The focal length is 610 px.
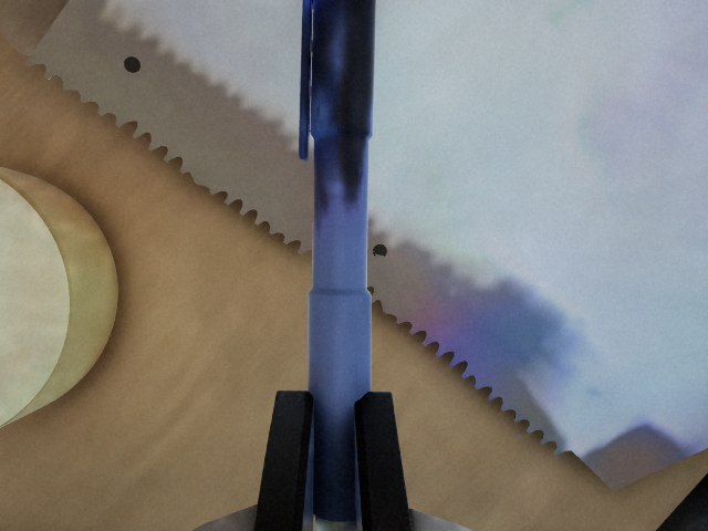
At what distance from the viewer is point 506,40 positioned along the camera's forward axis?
227 millimetres

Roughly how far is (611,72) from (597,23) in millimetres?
19

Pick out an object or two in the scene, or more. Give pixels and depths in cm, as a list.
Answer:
- blue pen (335, 334): 10.6 cm

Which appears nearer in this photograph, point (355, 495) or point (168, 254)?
point (355, 495)

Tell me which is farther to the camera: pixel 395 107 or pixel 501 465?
pixel 501 465

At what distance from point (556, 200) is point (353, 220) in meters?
0.14

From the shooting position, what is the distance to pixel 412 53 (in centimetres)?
22.4

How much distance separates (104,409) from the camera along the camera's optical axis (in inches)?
9.36

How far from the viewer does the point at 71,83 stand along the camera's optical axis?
0.656ft

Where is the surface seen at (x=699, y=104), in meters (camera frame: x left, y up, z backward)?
(-0.122, 0.057, -0.215)

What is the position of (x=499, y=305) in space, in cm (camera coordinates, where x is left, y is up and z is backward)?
(-5.4, -1.5, -22.5)

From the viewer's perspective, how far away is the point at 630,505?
0.24m

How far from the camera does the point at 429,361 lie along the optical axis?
24.2 cm

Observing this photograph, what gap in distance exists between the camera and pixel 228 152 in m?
0.21

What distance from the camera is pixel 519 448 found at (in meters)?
0.24

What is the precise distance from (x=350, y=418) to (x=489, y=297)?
130mm

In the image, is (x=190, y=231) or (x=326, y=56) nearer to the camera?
(x=326, y=56)

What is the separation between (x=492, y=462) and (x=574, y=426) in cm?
3.6
